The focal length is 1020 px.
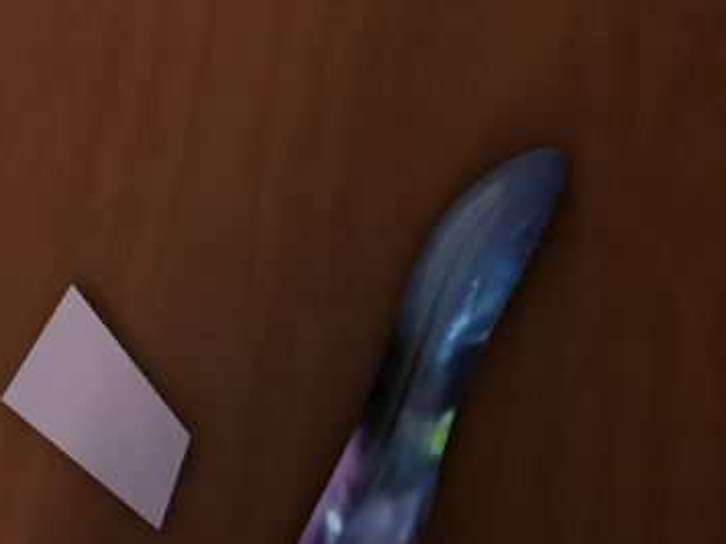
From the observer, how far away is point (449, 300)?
369mm

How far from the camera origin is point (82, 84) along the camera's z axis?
421 mm

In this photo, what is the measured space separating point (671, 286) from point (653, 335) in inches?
0.83

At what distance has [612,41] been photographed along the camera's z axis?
0.42 m

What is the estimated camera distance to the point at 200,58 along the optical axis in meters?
0.42

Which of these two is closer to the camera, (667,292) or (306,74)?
(667,292)

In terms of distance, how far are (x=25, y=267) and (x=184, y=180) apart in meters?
0.07

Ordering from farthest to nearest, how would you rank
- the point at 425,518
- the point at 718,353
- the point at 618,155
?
the point at 618,155, the point at 718,353, the point at 425,518

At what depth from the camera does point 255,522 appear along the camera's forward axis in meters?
0.37

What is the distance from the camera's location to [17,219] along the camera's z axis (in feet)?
1.33

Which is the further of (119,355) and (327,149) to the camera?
(327,149)

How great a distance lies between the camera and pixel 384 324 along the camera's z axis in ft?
1.27

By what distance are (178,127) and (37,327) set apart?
95 millimetres

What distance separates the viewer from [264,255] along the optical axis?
1.304ft

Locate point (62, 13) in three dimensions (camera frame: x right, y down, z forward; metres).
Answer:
(-0.125, -0.108, 0.432)

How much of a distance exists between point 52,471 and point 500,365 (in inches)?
6.59

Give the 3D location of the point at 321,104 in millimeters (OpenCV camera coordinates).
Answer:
(-17, -68, 416)
